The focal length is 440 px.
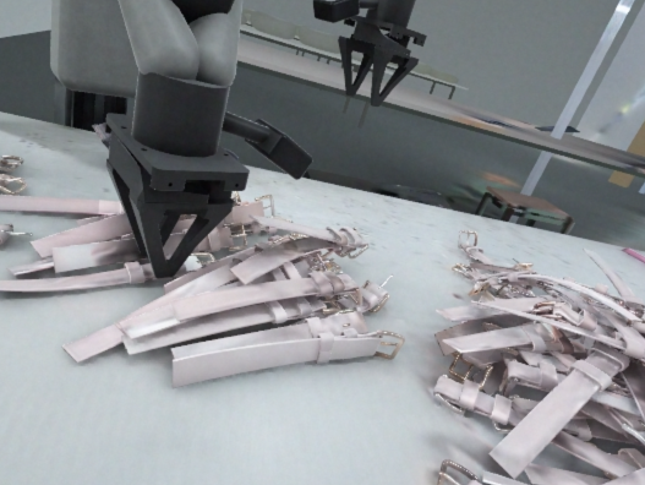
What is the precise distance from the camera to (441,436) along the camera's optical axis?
0.29 meters

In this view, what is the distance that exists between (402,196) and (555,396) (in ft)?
3.27

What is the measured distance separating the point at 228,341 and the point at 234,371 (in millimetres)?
21

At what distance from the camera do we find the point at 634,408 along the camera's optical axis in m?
0.30

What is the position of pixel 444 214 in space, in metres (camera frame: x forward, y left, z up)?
(0.724, -0.198, 0.044)

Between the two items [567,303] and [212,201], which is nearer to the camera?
[212,201]

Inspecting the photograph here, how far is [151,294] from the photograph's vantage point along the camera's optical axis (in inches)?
12.80

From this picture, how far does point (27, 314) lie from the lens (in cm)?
27.2

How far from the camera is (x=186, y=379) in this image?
25.8 centimetres

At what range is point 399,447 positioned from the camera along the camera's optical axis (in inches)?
10.53

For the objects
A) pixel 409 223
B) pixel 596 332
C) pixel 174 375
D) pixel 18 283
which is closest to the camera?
pixel 174 375

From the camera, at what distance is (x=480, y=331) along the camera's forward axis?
0.36m

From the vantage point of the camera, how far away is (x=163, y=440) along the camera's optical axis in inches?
8.84

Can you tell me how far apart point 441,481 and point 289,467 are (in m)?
0.09

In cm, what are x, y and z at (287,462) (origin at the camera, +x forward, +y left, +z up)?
(23.5, 1.9, -11.8)

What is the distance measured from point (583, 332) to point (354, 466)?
19.1cm

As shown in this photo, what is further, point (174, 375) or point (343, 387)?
point (343, 387)
